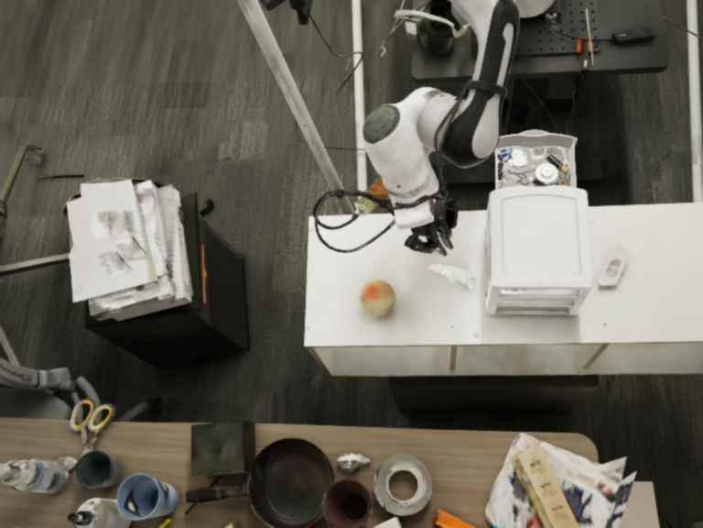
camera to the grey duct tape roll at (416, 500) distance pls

4.5 ft

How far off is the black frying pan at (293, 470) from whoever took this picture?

4.8 ft

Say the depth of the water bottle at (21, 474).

4.4 ft

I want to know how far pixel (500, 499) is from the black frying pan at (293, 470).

1.4 ft

